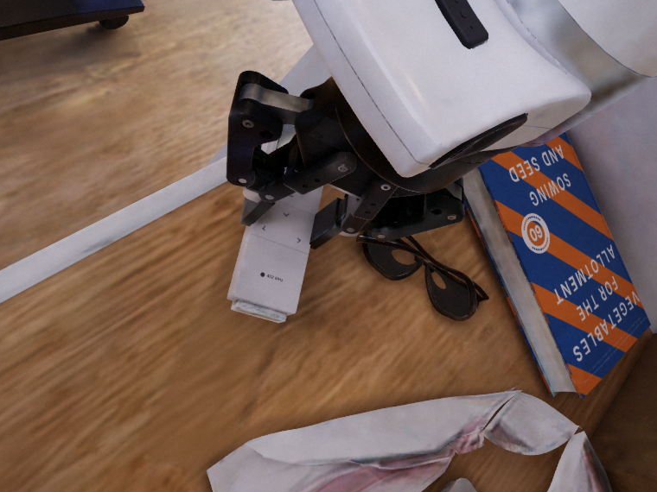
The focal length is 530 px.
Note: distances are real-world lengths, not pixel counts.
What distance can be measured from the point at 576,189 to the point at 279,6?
3.548 feet

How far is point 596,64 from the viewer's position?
0.478ft

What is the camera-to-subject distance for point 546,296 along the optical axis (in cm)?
46.4

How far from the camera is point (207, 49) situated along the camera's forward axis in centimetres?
124.0

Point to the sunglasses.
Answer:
(455, 297)

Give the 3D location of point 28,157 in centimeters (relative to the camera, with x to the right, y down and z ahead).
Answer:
(-54.7, -16.3, 101.4)

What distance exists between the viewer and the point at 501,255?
480 millimetres

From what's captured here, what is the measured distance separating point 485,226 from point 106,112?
0.89 m

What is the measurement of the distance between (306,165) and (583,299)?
353 millimetres

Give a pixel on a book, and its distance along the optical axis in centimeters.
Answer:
(575, 299), 48.3 centimeters

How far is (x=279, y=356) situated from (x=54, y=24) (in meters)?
0.88

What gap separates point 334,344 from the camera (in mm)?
396

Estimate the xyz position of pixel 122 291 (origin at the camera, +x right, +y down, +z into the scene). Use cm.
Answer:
(-12.6, 2.8, 33.5)

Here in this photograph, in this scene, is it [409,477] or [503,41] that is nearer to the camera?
[503,41]

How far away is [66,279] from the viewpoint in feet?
1.06

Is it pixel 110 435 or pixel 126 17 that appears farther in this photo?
pixel 126 17

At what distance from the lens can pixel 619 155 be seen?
52.1cm

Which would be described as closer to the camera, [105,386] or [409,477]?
[105,386]

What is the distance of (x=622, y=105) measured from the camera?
1.618ft

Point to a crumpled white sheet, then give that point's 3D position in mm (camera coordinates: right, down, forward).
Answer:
(370, 474), at (30, 160, 367)
